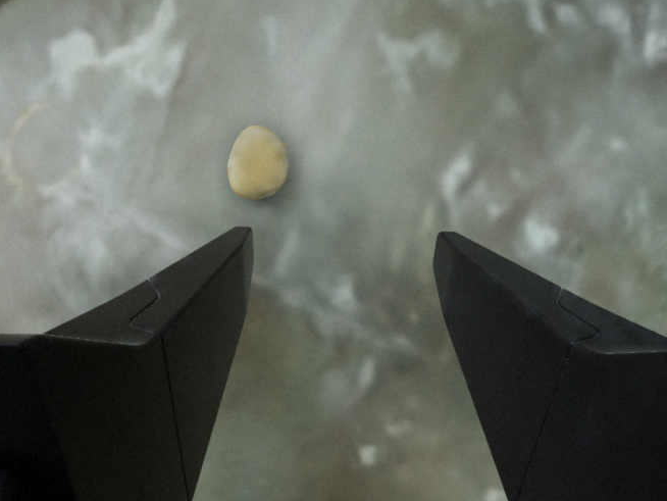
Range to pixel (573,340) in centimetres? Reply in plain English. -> Roughly 6.2 cm.
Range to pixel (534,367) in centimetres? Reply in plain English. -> Roughly 7.1 cm.
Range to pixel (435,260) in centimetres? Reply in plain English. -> Roughly 11.1 cm.
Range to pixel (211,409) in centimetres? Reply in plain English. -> Roughly 8.4 cm.
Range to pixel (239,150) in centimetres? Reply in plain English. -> Roughly 17.2 cm.
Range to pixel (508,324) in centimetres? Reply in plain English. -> Roughly 7.7 cm.
